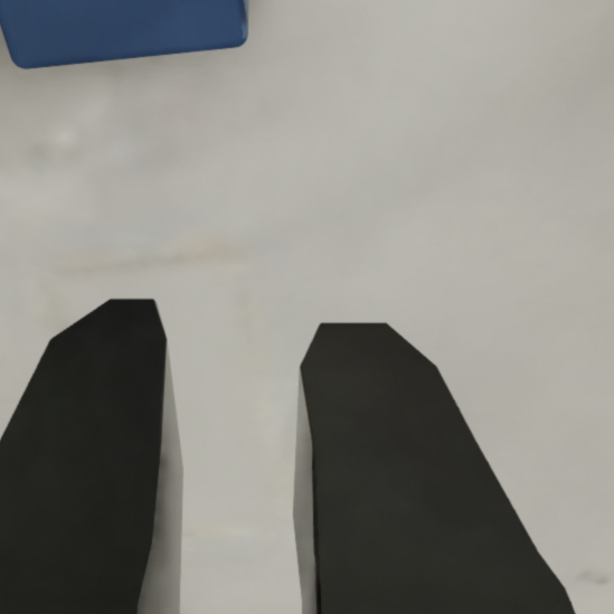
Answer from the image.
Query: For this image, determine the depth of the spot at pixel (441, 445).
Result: 0.076 m
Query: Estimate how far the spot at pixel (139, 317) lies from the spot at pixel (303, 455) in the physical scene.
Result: 0.019 m
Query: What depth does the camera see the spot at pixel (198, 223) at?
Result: 0.171 m
